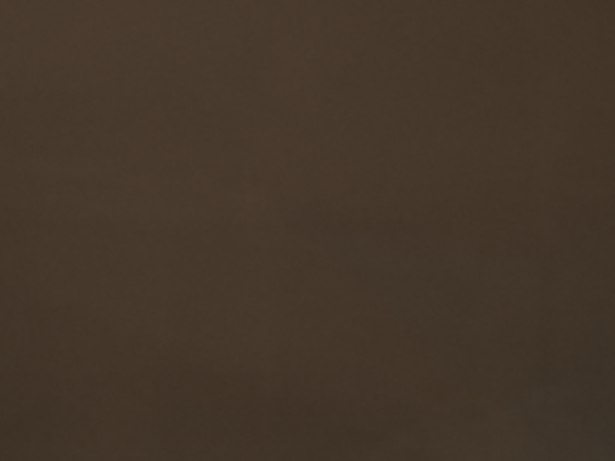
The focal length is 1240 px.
Q1. Estimate the camera's range to the spot at (606, 411). Use inches. Tell me briefly.
A1. I'd estimate 2.3 inches.

Q2. How far does the camera sit from the spot at (214, 367) in inches? Tell me briefly.
A2. It's 2.2 inches away.

Q3. If I'm looking through this camera, how far away is the spot at (241, 62) in inches? Tell me briefly.
A3. Approximately 2.4 inches.

Q4. The spot at (87, 405) is how far from the camera in inches? Tell me briefly.
A4. It's about 2.2 inches away.

Q5. Tell me how far into the scene the spot at (261, 85) sits, measured from the camera. Use inches. Tell me briefly.
A5. It's 2.4 inches away.

